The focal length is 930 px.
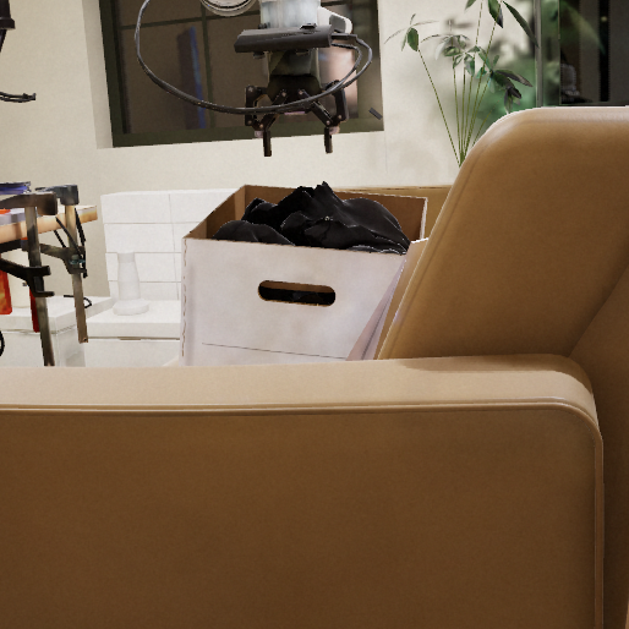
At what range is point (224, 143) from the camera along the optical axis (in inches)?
129.22

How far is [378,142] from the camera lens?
10.098 feet

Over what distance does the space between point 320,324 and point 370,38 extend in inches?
84.84

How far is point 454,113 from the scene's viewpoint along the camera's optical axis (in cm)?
296.6

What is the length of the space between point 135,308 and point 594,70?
166.0 cm

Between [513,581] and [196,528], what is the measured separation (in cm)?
18.3

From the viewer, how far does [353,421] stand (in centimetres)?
51.7

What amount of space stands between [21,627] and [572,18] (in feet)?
9.07

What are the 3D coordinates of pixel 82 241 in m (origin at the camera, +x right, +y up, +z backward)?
(-0.386, 0.121, -1.541)

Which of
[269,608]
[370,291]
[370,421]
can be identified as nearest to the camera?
[370,421]

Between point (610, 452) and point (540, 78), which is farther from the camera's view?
point (540, 78)

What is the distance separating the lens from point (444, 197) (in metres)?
2.33

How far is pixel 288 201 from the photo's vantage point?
1.34m

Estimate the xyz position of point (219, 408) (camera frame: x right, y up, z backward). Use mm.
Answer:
(-55, -54, -536)

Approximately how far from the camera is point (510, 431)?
0.50m

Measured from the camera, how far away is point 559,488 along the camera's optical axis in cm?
50.4

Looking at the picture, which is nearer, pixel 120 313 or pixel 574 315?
pixel 574 315
